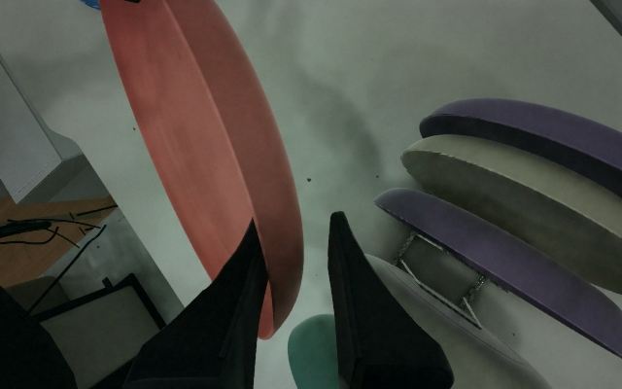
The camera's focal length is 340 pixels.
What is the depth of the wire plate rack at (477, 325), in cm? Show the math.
Physical size: about 3.8 cm
Opposite edges: (435, 298), (461, 259)
Size in the image = sqrt((461 - 435)^2 + (298 - 259)^2) = 47 px
Distance from the camera = focal length * physical size / size in the image = 340 * 3.8 / 47 = 27.5 cm
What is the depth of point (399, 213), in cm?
22.7
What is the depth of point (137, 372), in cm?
7.2
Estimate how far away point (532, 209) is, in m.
0.293
